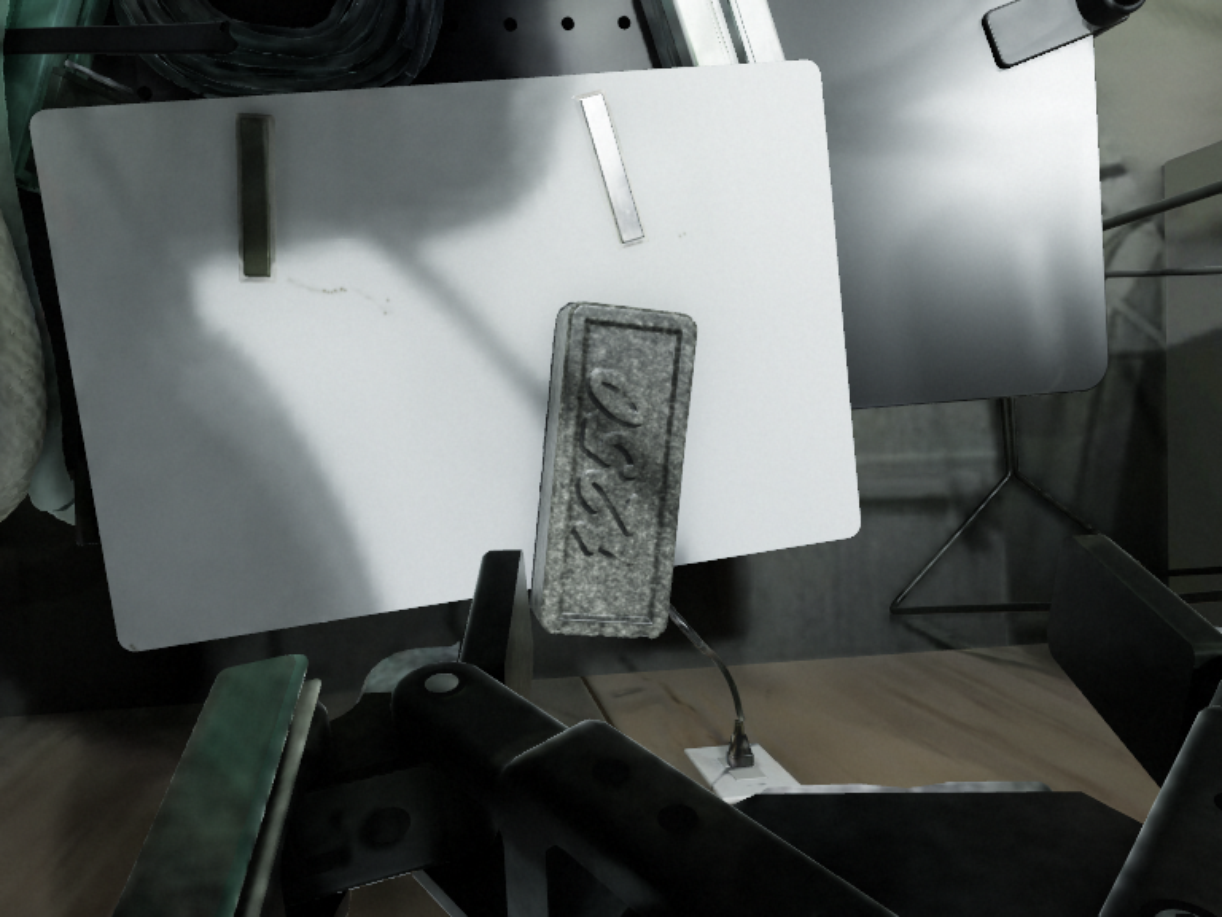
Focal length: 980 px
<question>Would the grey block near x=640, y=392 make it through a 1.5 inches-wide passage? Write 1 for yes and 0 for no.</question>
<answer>0</answer>
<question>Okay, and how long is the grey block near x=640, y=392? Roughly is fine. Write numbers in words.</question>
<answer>five inches</answer>
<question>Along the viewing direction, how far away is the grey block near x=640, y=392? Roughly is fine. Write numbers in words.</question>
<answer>fifteen inches</answer>
